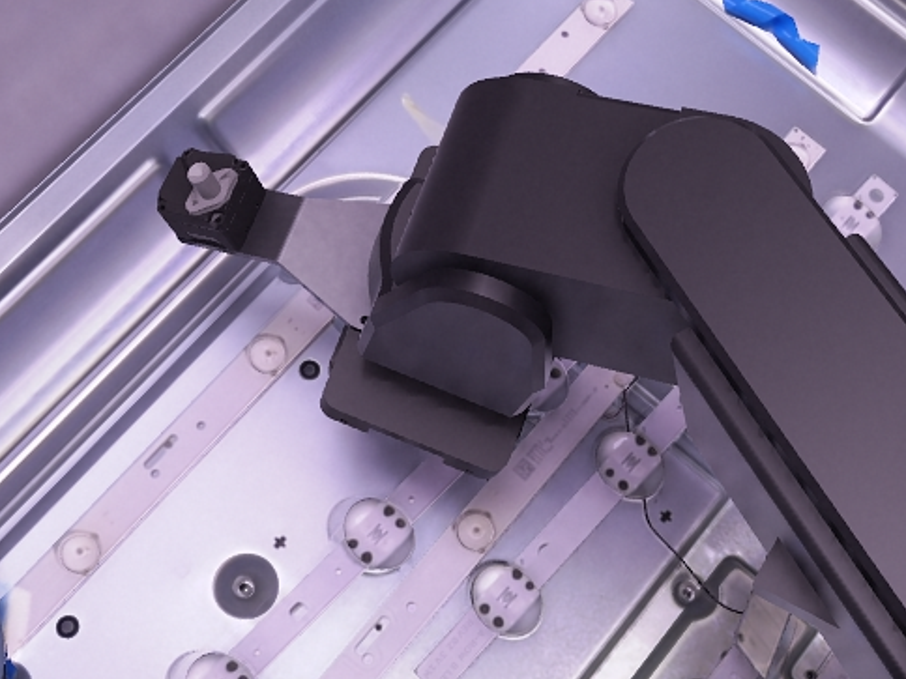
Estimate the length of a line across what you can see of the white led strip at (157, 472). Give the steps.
True size ~ 1.8 cm
Edge pixels: (138, 455), (172, 486)
Size in pixels = sqrt((172 - 138)**2 + (486 - 455)**2) = 46 px
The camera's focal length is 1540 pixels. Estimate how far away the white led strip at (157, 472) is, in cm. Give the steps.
Distance = focal length * true size / size in pixels = 1540 * 1.8 / 46 = 60.3 cm
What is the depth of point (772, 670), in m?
0.596
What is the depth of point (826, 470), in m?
0.351
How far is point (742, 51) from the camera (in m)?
0.687
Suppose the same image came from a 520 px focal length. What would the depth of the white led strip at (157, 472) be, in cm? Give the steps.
Distance = focal length * true size / size in pixels = 520 * 1.8 / 46 = 20.3 cm
